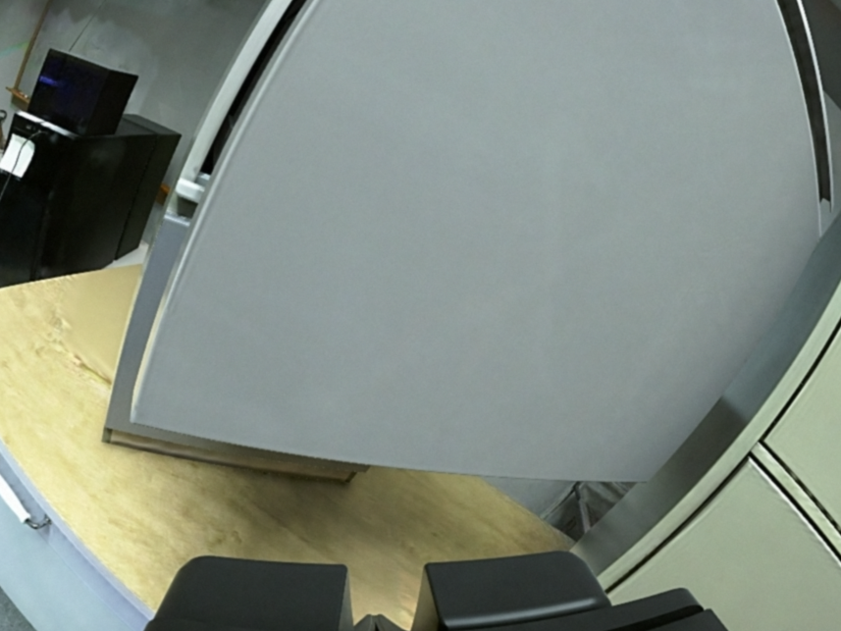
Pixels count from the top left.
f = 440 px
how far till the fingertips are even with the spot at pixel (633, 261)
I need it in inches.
1.4 in in the pointing direction.
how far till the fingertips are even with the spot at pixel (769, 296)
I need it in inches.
4.3 in in the pointing direction.
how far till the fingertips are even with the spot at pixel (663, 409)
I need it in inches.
4.2 in in the pointing direction.
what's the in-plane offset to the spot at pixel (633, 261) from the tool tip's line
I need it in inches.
Slide 3.8 in right and 4.9 in up.
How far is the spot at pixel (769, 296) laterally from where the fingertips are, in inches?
Should be 11.1 in right.
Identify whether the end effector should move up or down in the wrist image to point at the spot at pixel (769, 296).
Up, as the camera sees it.
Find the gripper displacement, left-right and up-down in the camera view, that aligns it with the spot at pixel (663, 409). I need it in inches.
7.2 in right and 1.3 in up in the end effector's frame.
